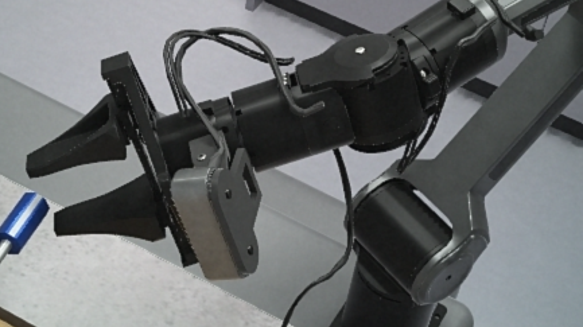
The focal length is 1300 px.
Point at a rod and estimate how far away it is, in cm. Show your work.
Pixel: (12, 236)
Edges: (2, 223), (28, 241)
Apparent size = √((28 − 2)² + (241 − 223)²) = 32 px
Actual size ≈ 2.1 cm
Depth = focal length × actual size / apparent size = 1300 × 2.1 / 32 = 85.3 cm
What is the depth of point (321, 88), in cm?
83.2
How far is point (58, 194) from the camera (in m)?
1.213
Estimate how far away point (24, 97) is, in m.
1.303
